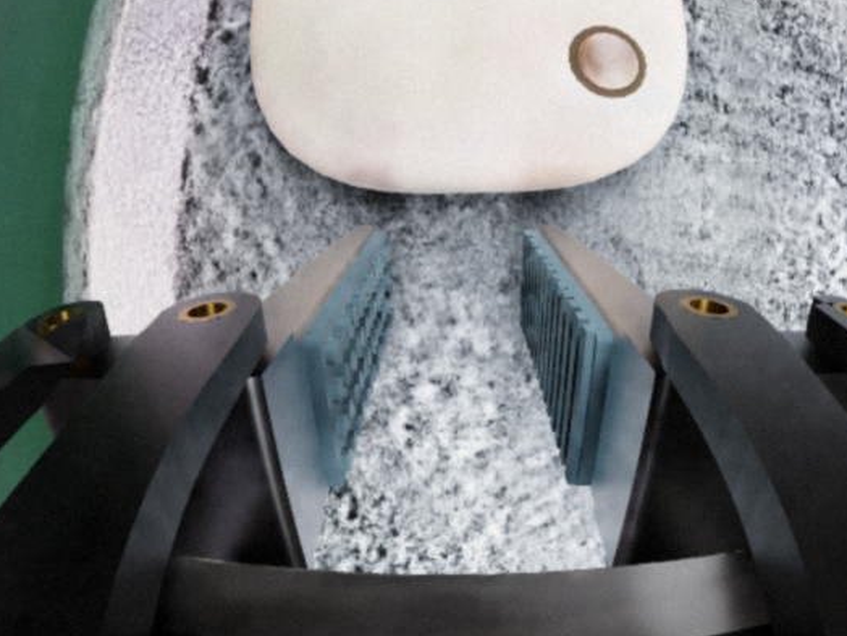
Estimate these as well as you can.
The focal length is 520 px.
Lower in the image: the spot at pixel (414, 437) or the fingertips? In the image, the spot at pixel (414, 437) appears lower than the fingertips.
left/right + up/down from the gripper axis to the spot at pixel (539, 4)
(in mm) I'd say 20 millimeters right and 65 millimeters up.
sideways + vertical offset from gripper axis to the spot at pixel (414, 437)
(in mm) Move 12 millimeters left and 49 millimeters down.
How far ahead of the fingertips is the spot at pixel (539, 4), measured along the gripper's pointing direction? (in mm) Around 20 millimeters forward.
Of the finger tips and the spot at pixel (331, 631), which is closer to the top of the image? The finger tips are closer to the top edge than the spot at pixel (331, 631).
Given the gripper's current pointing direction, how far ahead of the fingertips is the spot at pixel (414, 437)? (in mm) Estimated 10 millimeters.
